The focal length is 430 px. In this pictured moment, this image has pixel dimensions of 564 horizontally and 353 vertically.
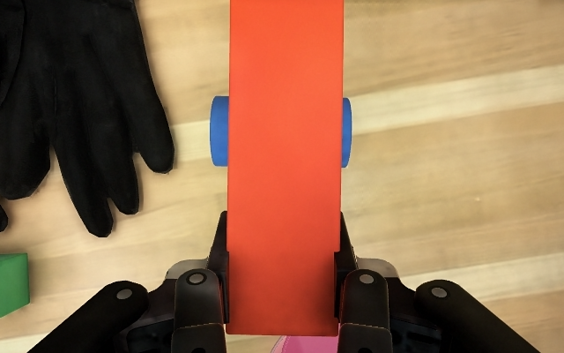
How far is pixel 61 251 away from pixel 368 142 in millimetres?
231

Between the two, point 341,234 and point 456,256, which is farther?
point 456,256

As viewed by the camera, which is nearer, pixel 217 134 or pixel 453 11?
pixel 217 134

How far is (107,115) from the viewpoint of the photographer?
28.8 centimetres

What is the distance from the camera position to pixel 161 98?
0.996 ft

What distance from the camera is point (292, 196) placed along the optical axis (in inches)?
5.34

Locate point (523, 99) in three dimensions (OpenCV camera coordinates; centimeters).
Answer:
(17.0, -5.5, 30.4)

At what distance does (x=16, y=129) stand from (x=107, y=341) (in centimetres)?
22.2

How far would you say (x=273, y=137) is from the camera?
0.444 ft

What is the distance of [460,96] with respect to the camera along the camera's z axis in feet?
0.997

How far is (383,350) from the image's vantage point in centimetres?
9.3

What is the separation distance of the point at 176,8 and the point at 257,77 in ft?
0.658

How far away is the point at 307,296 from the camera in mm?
136

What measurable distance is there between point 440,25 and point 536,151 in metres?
0.112

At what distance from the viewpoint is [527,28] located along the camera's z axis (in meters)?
0.304

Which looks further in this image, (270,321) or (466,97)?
(466,97)

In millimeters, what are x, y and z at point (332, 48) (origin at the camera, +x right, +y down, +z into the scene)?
(16, -40, 135)
